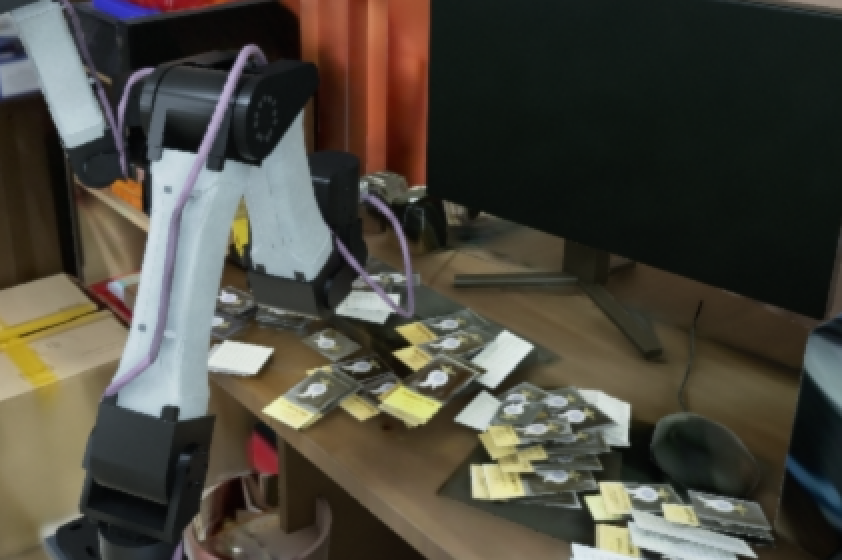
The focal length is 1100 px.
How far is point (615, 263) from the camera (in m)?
1.350
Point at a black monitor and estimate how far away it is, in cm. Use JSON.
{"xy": [617, 107], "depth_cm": 115.4}
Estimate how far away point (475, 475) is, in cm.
98.7
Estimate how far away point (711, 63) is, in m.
1.070
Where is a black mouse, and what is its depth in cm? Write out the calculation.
Position in the image: (681, 447)
Opposite edges: (654, 434), (759, 479)
Size in pixels = sqrt((759 - 654)**2 + (479 - 434)**2) = 114 px
Real size ~ 9.7 cm
Distance = focal length * real size / size in pixels = 1100 * 9.7 / 114 = 93.6 cm
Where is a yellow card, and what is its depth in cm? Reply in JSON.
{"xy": [679, 515], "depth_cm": 91.4}
